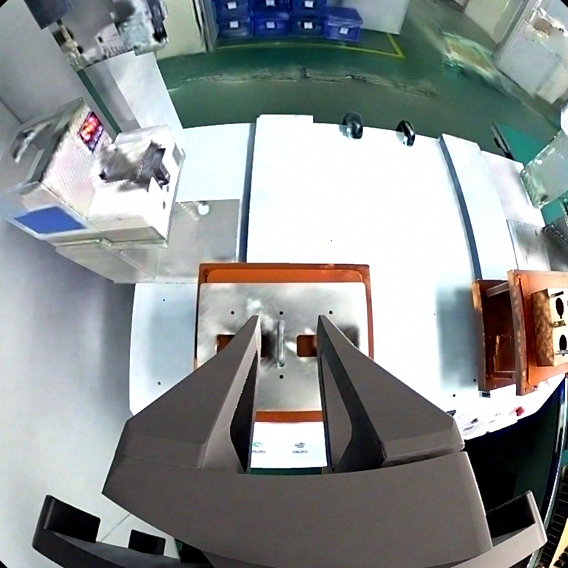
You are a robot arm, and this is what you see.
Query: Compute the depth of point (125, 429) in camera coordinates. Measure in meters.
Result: ~0.043 m
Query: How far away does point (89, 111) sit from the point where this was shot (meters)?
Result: ~0.208 m
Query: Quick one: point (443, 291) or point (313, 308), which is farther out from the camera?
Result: Point (443, 291)
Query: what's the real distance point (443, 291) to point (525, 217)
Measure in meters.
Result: ~0.388 m
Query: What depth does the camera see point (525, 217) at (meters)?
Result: ~0.506 m
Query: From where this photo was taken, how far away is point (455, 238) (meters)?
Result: ~0.485 m
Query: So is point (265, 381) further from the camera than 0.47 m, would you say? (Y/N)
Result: N
